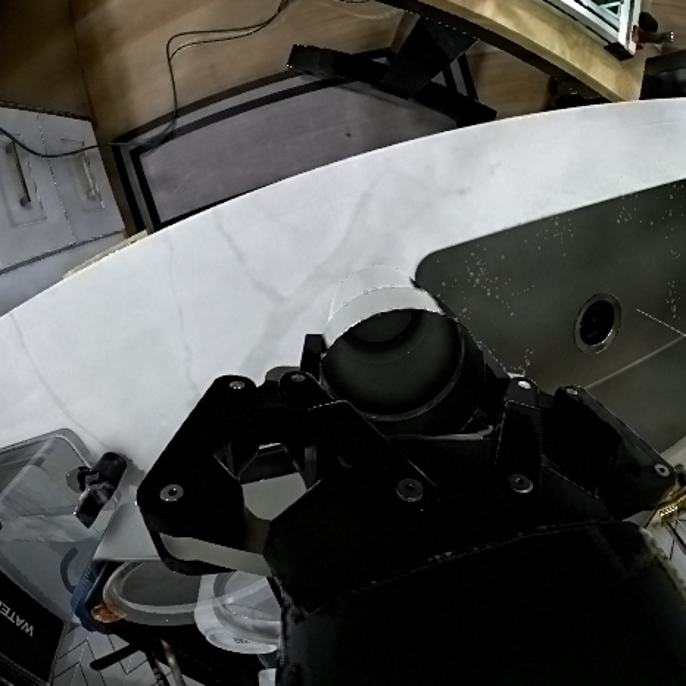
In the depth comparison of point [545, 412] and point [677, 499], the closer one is point [545, 412].
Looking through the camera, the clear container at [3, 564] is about 17.3 cm away.
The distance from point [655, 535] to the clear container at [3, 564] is 83.7 cm.
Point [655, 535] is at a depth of 42.4 cm.
